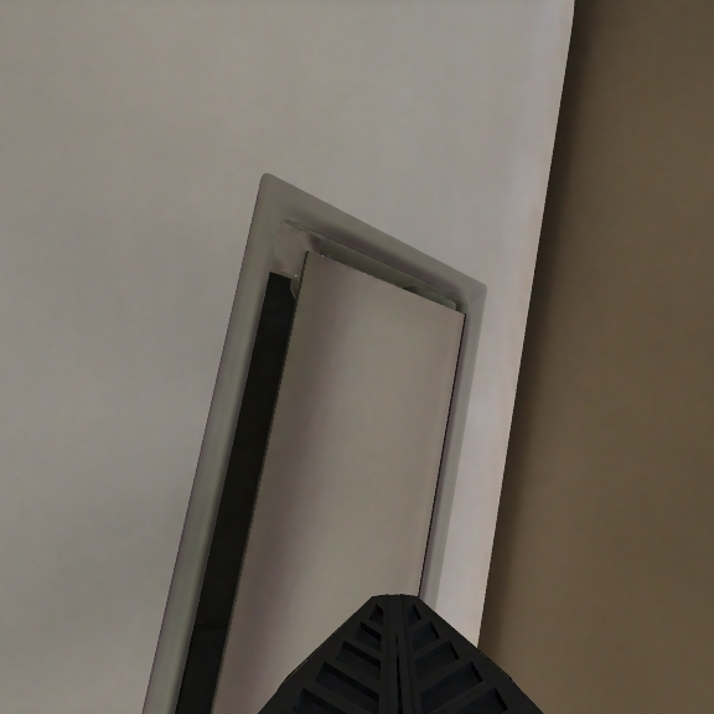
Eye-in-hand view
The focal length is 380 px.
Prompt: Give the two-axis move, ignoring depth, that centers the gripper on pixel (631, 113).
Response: Just 0.173 m right and 0.218 m up.

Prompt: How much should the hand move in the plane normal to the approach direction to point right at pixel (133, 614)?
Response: The gripper should go 0.083 m left and 0.028 m down.

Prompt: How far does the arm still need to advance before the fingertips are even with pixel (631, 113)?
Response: Approximately 0.205 m.

